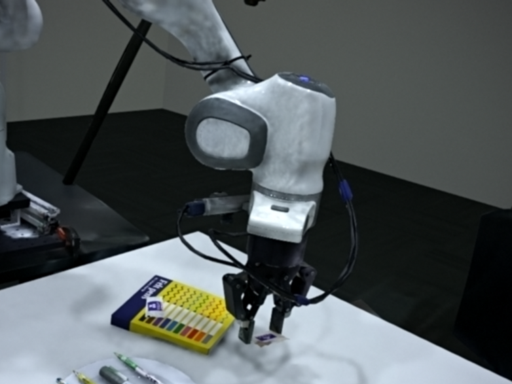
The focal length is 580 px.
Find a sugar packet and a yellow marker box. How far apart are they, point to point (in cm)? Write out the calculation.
Sugar packet: at (265, 336), depth ≈ 79.7 cm
Yellow marker box: at (201, 328), depth ≈ 88.6 cm
Difference in the image plane ≈ 8.6 cm
Depth difference = 88.6 − 79.7 = 8.9 cm
Straight-line distance = √(difference in the image plane² + depth difference²) = √(8.6² + 8.9²) = 12.4 cm
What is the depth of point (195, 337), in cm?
85.9
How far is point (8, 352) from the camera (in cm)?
80.5
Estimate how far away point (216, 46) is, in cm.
78.6
